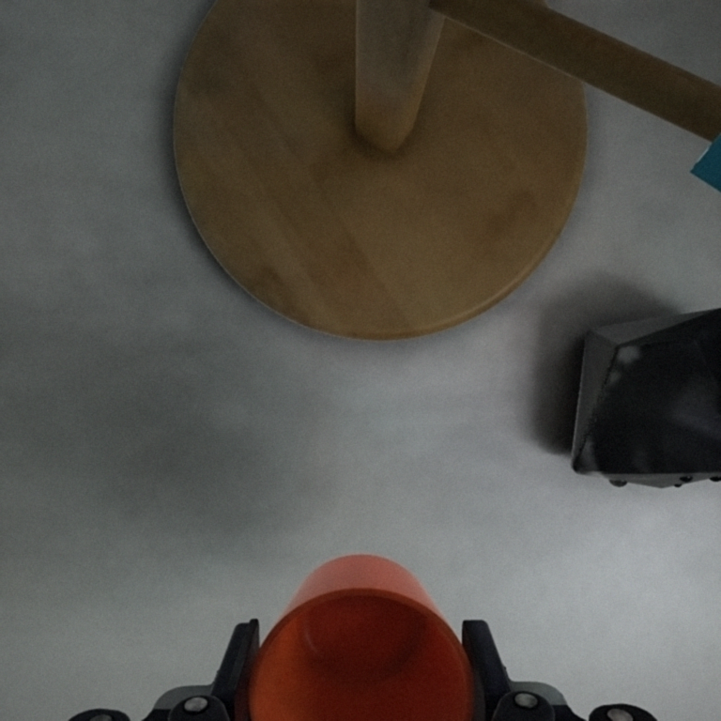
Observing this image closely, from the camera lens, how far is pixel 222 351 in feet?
0.892

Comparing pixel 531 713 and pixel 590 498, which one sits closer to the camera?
pixel 531 713

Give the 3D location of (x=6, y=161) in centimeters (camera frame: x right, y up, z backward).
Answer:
(-14.6, 8.2, -26.7)

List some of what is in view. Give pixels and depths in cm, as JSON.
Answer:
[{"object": "wooden stand", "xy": [316, 155], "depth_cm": 25.3}]

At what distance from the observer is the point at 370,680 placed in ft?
0.675

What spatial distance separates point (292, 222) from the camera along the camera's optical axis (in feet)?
0.835

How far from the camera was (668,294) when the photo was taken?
273mm

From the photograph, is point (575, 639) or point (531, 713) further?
point (575, 639)

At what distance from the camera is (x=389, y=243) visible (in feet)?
0.837

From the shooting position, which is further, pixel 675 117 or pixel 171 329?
pixel 171 329

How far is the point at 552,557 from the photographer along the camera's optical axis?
0.278 meters

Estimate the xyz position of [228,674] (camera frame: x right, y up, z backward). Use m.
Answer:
(-0.032, -0.076, -0.156)

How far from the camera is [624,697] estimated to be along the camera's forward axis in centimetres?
28.2

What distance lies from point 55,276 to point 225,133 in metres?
0.093

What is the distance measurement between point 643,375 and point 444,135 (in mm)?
117

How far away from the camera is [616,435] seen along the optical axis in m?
0.241

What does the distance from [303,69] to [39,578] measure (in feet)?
0.776

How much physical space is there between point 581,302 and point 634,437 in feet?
0.206
